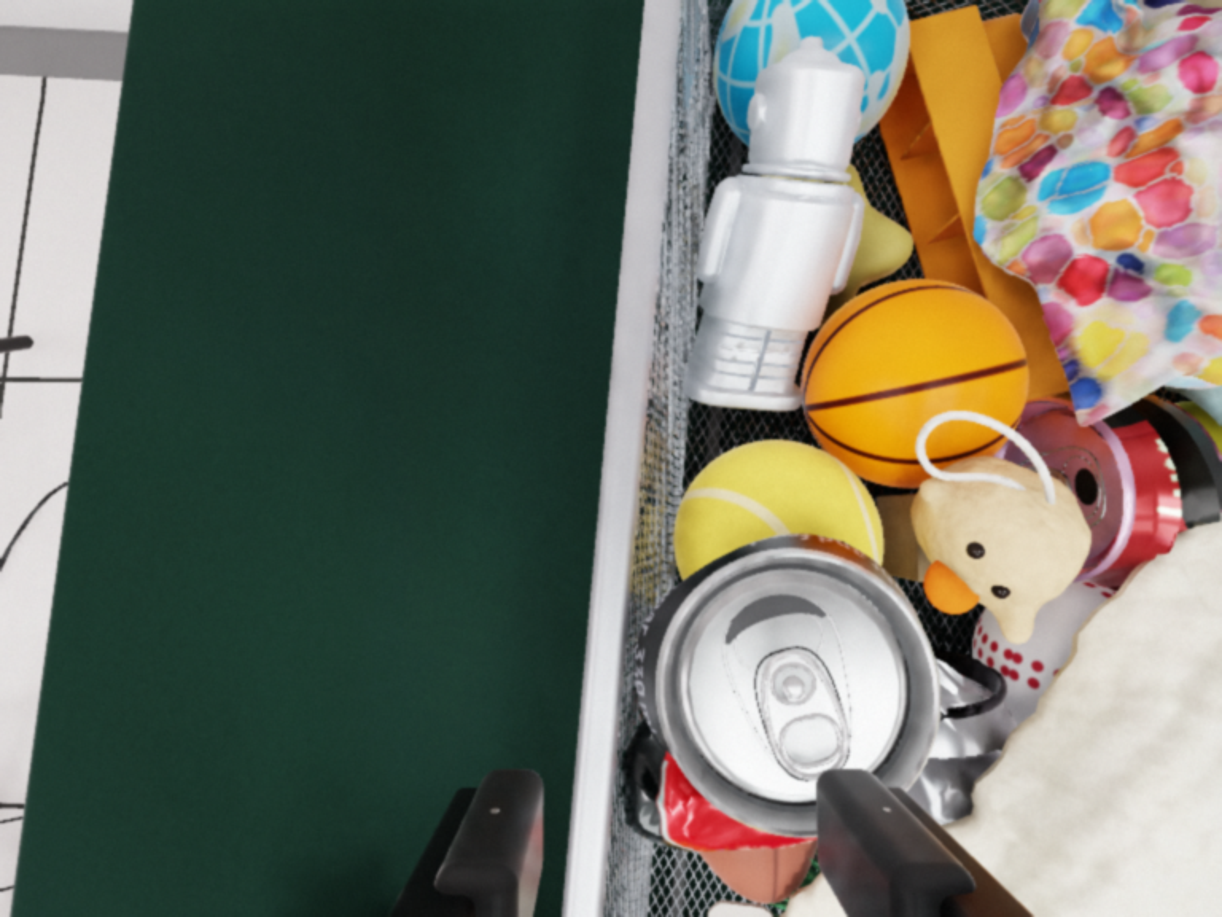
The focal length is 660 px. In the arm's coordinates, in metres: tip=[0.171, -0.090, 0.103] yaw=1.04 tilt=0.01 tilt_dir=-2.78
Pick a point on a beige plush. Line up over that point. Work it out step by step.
Beige plush: at (1035, 537)
Spot straight below the gripper: (661, 733)
Error right in the picture ~ 0.088 m
Error up in the picture ~ 0.046 m
Picture right, in the arm's axes = (cos(yaw), sin(yaw)) = (cos(1.04), sin(1.04)) = (0.506, 0.862)
Picture up, in the arm's axes = (-sin(yaw), cos(yaw)) = (-0.862, 0.506)
Move = error right * picture right + error up * picture up = 0.088 * (0.506, 0.862) + 0.046 * (-0.862, 0.506) = (0.005, 0.099) m
New position = tip + move = (0.171, -0.090) + (0.005, 0.099) = (0.176, 0.009) m
Length of the move = sqrt(0.005**2 + 0.099**2) = 0.099 m
Lined up to begin with (within 0.02 m)? 0.099 >= 0.02, so no
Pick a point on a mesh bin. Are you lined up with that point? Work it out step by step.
Mesh bin: at (648, 147)
Spot straight below the gripper: (661, 733)
Error right in the picture ~ -0.003 m
Error up in the picture ~ 0.139 m
Picture right, in the arm's axes = (cos(yaw), sin(yaw)) = (cos(1.04), sin(1.04)) = (0.506, 0.862)
Picture up, in the arm's axes = (-sin(yaw), cos(yaw)) = (-0.862, 0.506)
Move = error right * picture right + error up * picture up = -0.003 * (0.506, 0.862) + 0.139 * (-0.862, 0.506) = (-0.121, 0.068) m
New position = tip + move = (0.171, -0.090) + (-0.121, 0.068) = (0.050, -0.022) m
Length of the move = sqrt((-0.121)**2 + 0.068**2) = 0.139 m
Lined up (within 0.02 m)? 0.139 >= 0.02, so no
